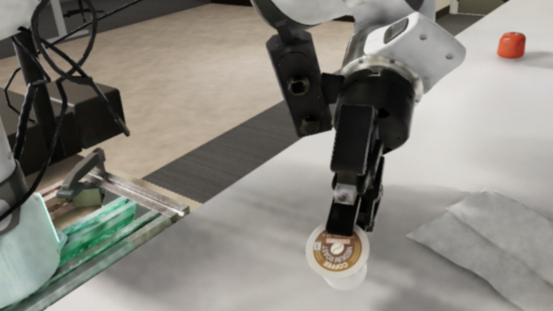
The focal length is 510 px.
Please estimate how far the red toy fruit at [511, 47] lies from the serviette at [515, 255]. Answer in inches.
26.8 inches
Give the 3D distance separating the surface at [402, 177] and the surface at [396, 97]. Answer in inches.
7.6 inches
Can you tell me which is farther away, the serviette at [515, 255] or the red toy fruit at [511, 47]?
the red toy fruit
